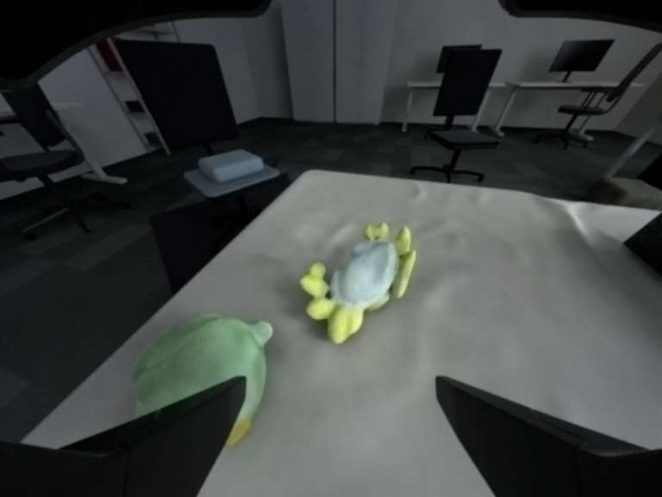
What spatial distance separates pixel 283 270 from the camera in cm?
26.1

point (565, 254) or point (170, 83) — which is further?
point (170, 83)

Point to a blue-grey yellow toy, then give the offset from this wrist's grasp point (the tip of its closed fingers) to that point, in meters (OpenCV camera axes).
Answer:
(361,278), offset (0.024, -0.036, 0.095)

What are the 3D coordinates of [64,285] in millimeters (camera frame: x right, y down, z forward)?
(-1581, 217, 1174)

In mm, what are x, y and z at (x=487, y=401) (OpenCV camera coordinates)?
(50, 49, 64)

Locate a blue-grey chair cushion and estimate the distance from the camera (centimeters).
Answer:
(246,166), 115.3 centimeters

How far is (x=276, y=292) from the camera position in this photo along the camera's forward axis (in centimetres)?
23.6

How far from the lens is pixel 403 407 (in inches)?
6.04

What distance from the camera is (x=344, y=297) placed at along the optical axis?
188 mm

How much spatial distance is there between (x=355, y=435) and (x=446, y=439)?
6.4 centimetres

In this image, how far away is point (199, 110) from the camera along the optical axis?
116.3cm

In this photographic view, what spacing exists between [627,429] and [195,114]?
169.5 cm

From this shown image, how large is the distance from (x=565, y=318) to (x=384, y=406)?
0.705 ft

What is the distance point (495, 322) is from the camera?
20.3cm

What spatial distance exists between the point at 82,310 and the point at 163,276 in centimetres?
36.6

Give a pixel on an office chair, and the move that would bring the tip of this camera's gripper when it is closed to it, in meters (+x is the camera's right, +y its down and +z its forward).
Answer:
[184, 108], offset (-0.826, -0.852, 1.024)

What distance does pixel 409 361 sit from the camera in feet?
0.578

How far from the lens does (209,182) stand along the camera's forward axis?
112.5 centimetres

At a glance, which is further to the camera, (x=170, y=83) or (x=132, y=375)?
(x=170, y=83)

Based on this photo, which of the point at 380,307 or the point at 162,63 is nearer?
the point at 380,307
